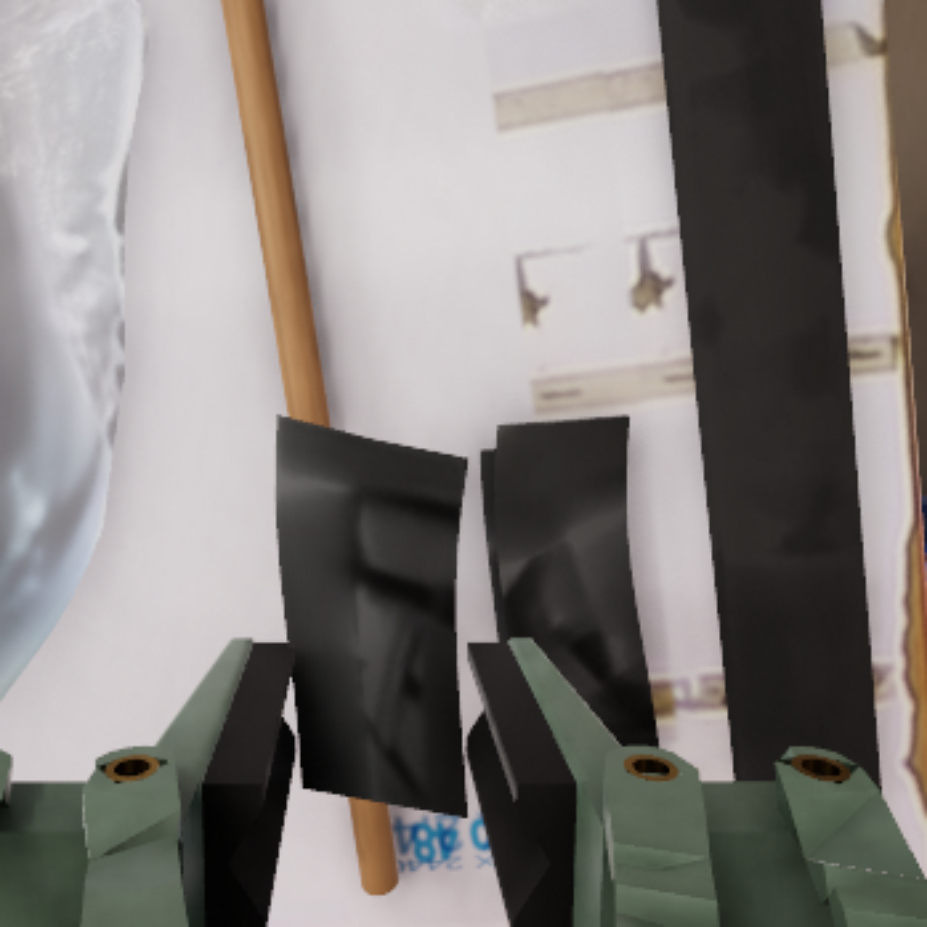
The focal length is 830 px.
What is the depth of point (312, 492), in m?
0.154
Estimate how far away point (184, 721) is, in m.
0.117
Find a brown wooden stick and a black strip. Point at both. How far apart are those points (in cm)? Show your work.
Brown wooden stick: pixel (277, 168), depth ~ 20.7 cm
Black strip: pixel (750, 200), depth ~ 20.1 cm
Difference in the image plane ~ 11.6 cm
Depth difference = 20.7 - 20.1 = 0.6 cm
Distance = sqrt(difference in the image plane**2 + depth difference**2) = sqrt(11.6**2 + 0.6**2) = 11.6 cm
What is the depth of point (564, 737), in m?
0.113
